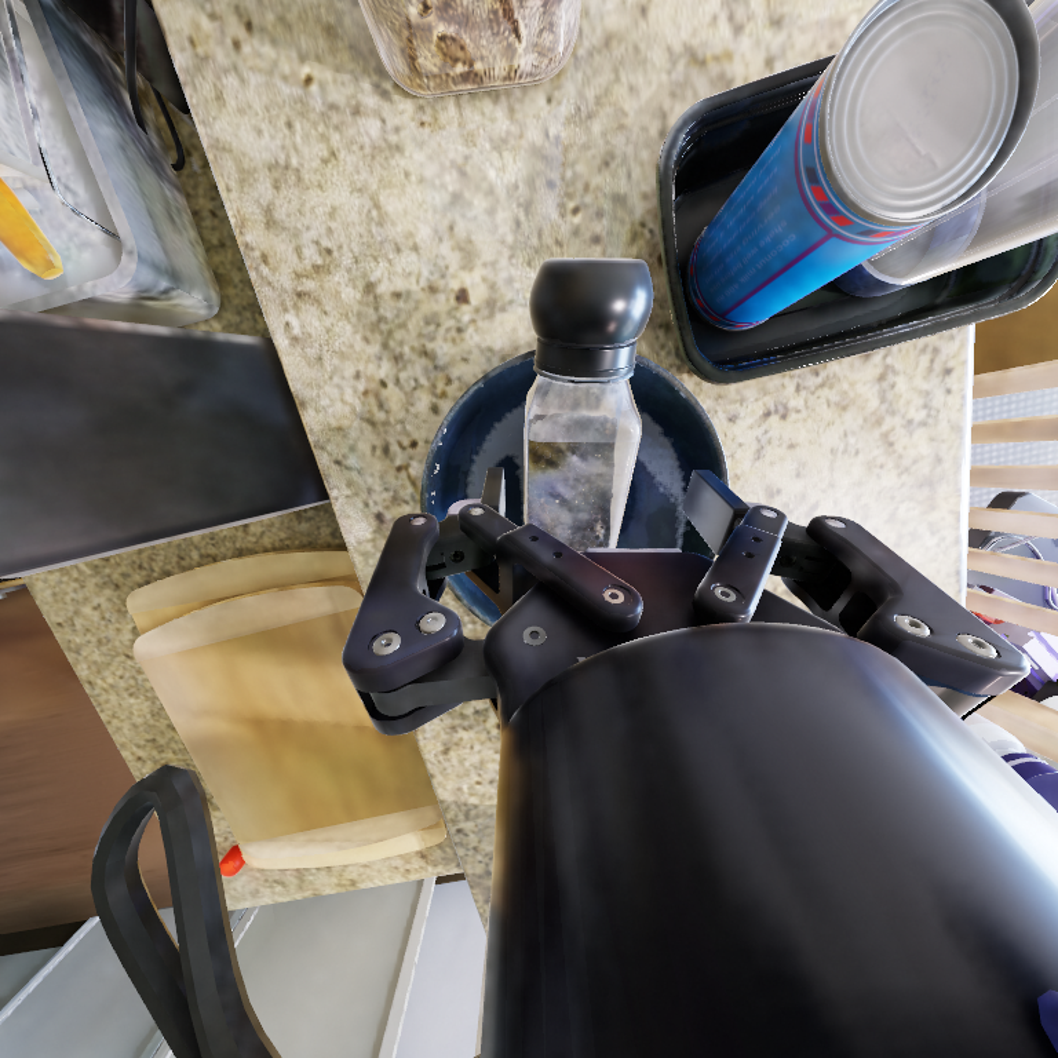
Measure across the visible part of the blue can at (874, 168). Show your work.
True size ≈ 7.0 cm
Opposite edges: (795, 109), (939, 217)
Size in the image = √((939 - 795)² + (217 - 109)²) = 180 px
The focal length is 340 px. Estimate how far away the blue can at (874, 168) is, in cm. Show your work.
Distance from the camera = focal length · true size / size in the image = 340 · 7.0 / 180 = 13.2 cm
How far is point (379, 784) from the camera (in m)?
0.423
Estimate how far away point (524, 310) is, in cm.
23.7
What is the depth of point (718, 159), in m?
0.204
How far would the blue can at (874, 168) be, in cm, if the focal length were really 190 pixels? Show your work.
Distance from the camera = focal length · true size / size in the image = 190 · 7.0 / 180 = 7.4 cm
